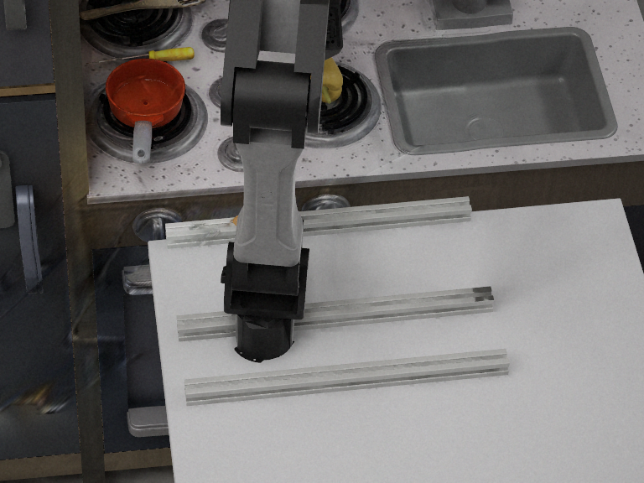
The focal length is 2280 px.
Prompt: Report the point-to-point distance between the orange container located at column 146, row 94 and the yellow handled utensil located at column 166, row 56.
A) 0.08 m
B) 0.05 m
Response: A) 0.08 m

Prompt: How far is the surface at column 594, row 465 located from the surface at column 214, row 25?
A) 0.53 m
B) 0.76 m
Response: B) 0.76 m

Prompt: How far into the scene is the surface at column 303, row 269, counting from the camera?
A) 2.28 m
B) 5.82 m
C) 1.43 m
D) 3.64 m
Response: A) 2.28 m

Prompt: What depth does the camera see the orange container located at column 146, row 94 at?
A) 5.21 m
B) 2.60 m
C) 20.87 m
D) 10.43 m
Response: B) 2.60 m

Prompt: If I drew a straight line from the surface at column 491, row 111 to the surface at column 303, row 269, how long would it be?
A) 0.37 m
B) 0.53 m
Response: B) 0.53 m

Prompt: How far away from the viewer does the yellow handled utensil located at column 166, row 56 sit?
A) 2.66 m
B) 4.75 m
Response: A) 2.66 m

Prompt: Find the depth of the surface at column 525, row 337.
A) 3.79 m
B) 2.36 m
Response: B) 2.36 m

Prompt: Say the depth of the surface at column 277, row 3.
A) 3.98 m
B) 0.57 m
C) 1.09 m
D) 2.09 m
Response: D) 2.09 m

